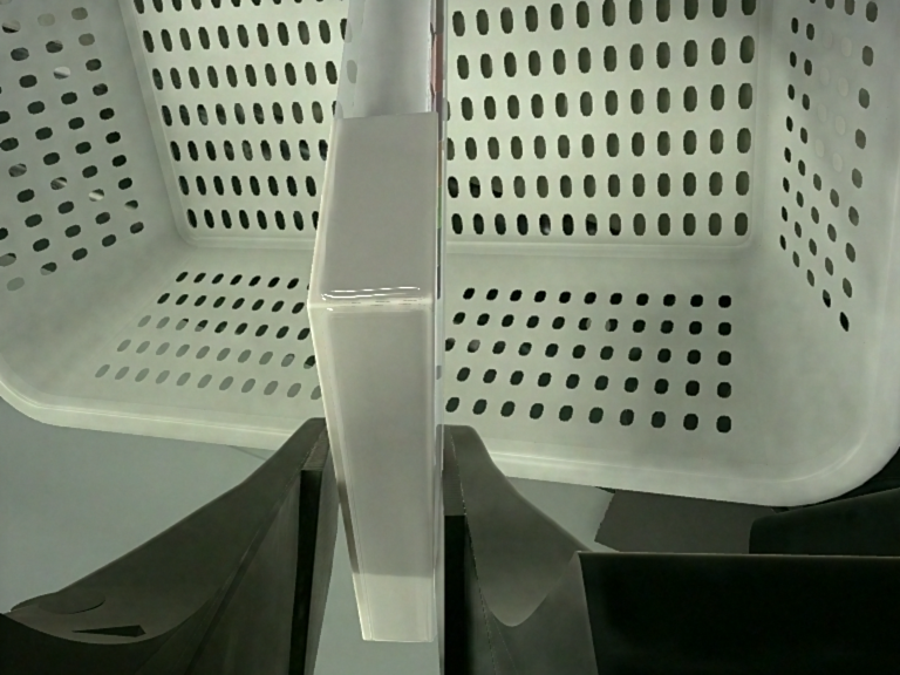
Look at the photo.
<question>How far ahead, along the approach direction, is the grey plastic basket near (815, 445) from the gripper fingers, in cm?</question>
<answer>5.9 centimeters.</answer>
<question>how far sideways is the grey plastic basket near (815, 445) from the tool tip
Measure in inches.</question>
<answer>4.6 inches to the right.</answer>
